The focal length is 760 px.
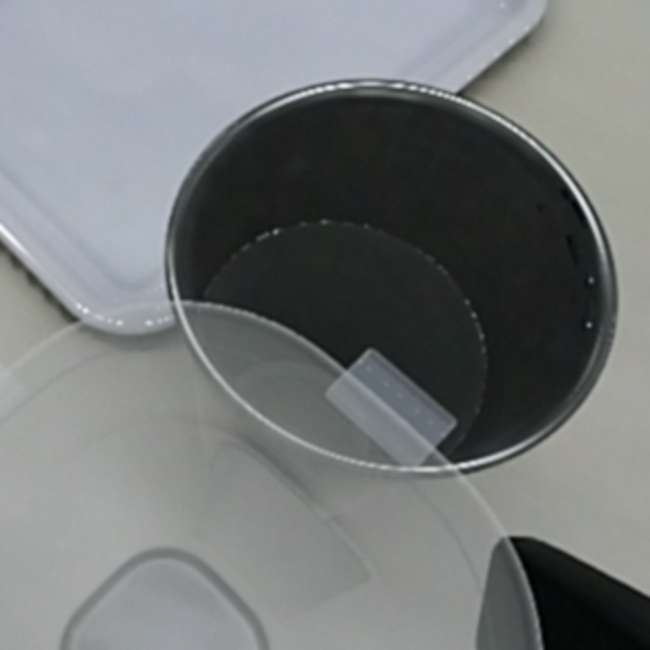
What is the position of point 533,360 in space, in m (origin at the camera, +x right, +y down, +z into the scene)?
(0.043, 0.008, 0.181)

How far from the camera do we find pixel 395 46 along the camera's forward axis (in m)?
0.350

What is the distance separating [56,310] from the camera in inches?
10.64

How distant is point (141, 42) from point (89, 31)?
2.3 cm

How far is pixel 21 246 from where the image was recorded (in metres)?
0.265

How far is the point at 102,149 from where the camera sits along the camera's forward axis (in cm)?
30.0

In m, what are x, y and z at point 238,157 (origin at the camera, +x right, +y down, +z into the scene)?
(-0.020, -0.036, 0.169)

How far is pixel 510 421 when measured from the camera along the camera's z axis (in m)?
0.168

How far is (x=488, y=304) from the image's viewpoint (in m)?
0.203

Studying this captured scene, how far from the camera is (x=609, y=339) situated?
15.9 cm

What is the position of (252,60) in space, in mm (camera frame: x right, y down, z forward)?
(-34, -111, 333)

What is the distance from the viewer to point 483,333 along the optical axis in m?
0.206

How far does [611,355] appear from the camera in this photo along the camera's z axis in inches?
12.13
